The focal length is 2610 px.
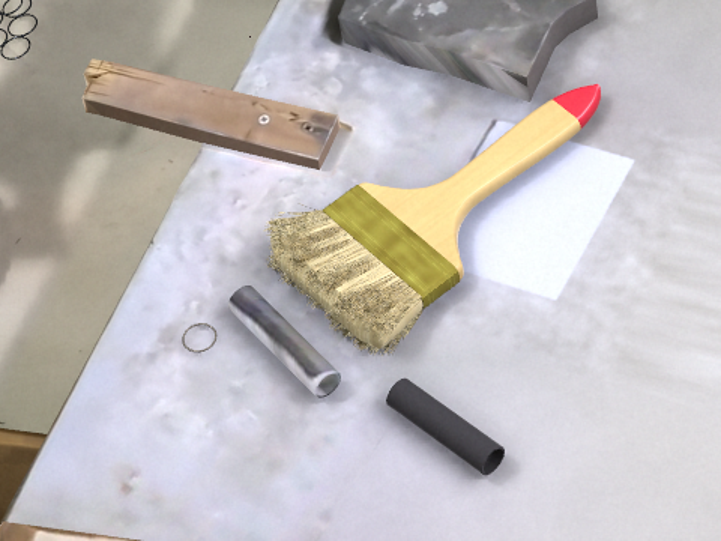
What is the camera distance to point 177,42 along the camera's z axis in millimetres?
1532

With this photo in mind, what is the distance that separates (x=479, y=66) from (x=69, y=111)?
300mm

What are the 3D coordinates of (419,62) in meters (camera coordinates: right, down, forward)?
(0.031, -0.107, 1.344)

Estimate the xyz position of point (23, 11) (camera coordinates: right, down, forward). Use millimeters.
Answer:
(-204, -157, 1585)

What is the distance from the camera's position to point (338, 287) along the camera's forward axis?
4.087 ft

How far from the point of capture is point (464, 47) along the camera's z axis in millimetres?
1327

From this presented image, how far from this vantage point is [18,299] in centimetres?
143.2

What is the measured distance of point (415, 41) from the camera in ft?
4.376

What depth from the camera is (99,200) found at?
1465 millimetres

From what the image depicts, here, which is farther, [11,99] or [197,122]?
[11,99]

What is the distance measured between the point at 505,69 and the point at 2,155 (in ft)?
1.122

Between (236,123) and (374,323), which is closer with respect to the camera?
(374,323)

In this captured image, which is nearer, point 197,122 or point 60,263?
point 197,122

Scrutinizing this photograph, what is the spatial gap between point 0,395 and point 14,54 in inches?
10.25

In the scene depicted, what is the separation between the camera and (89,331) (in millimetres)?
1403

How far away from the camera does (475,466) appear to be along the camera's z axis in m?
1.189
